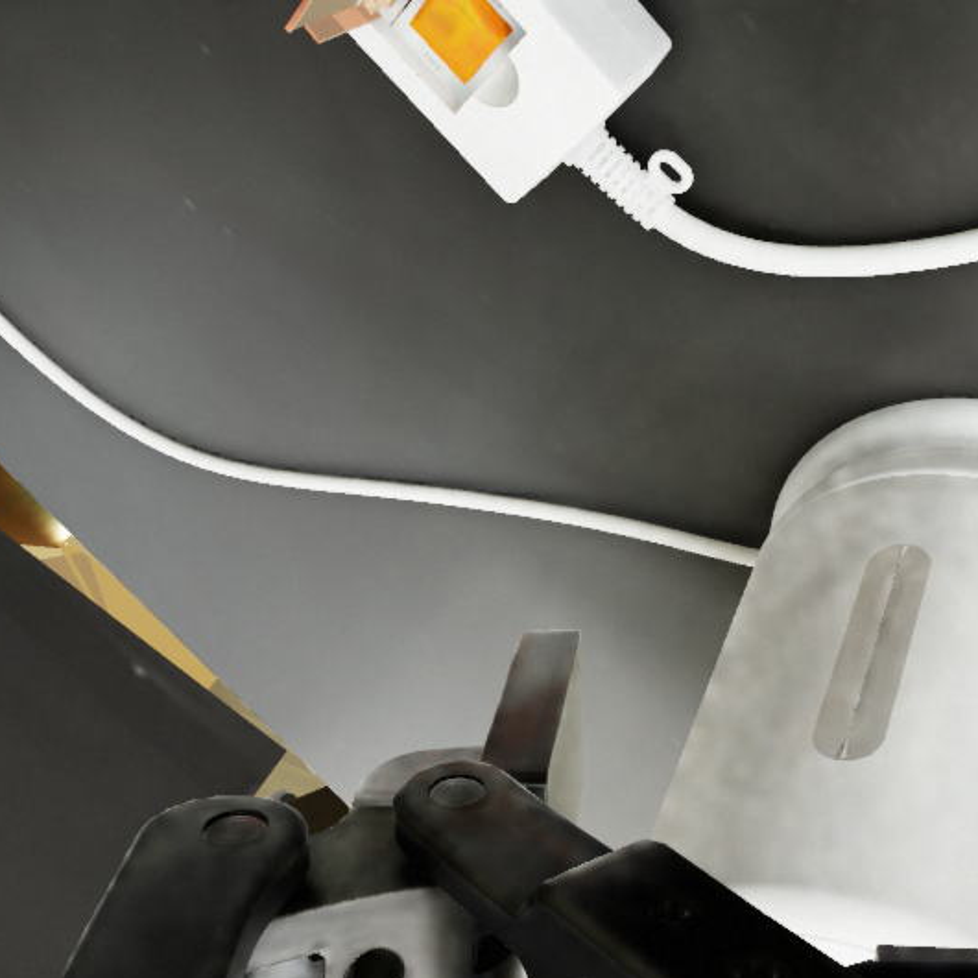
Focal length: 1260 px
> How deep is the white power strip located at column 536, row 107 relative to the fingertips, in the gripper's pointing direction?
6.7 in.
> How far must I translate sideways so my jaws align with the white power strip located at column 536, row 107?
Left 2.7 in.
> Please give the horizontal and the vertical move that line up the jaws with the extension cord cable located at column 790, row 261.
Left 0.1 in, up 1.2 in.
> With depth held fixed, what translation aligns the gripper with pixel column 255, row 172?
Left 6.8 in, up 2.0 in.
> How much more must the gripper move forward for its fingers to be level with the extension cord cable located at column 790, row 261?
7.6 in.
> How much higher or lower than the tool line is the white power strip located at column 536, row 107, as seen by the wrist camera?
Up 2.8 in.
